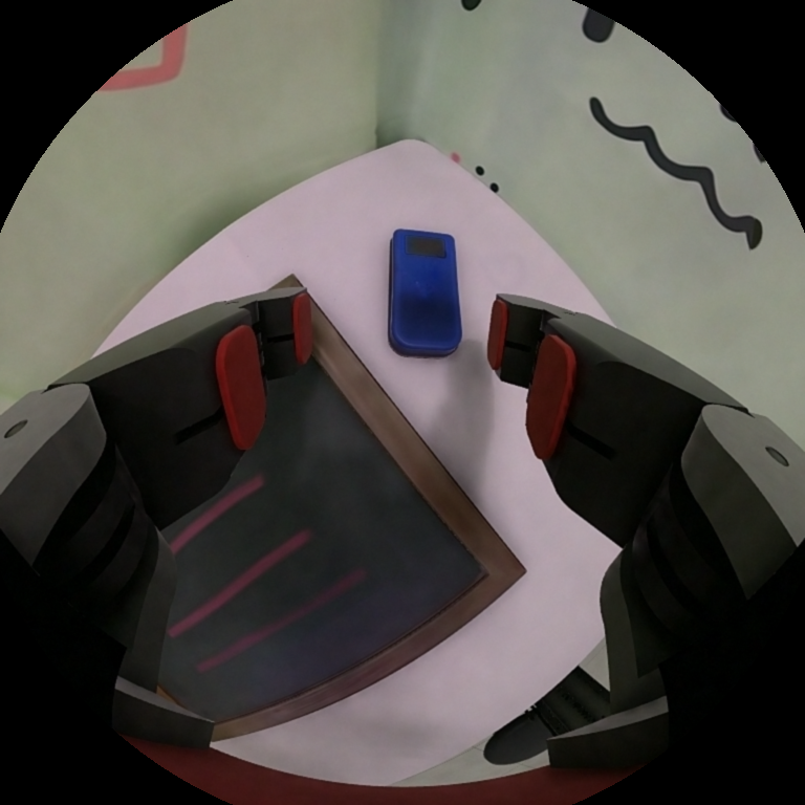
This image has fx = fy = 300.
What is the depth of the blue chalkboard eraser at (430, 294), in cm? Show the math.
Actual size ≈ 5.5 cm
Opposite edges: (387, 294), (458, 294)
Size in pixels = 458 − 387 = 71 px
Depth = focal length × actual size ÷ size in pixels = 300 × 5.5 ÷ 71 = 23.2 cm
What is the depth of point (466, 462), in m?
0.223
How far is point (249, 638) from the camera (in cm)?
16.7
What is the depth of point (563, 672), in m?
0.203
